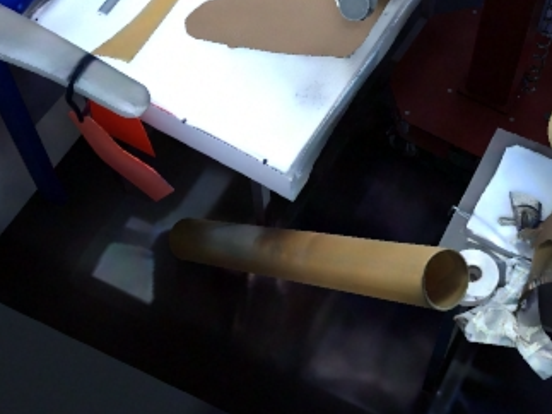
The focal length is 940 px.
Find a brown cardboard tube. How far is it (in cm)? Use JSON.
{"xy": [381, 279], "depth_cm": 201.8}
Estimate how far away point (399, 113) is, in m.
2.883
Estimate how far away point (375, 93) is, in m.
3.056
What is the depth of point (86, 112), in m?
2.125
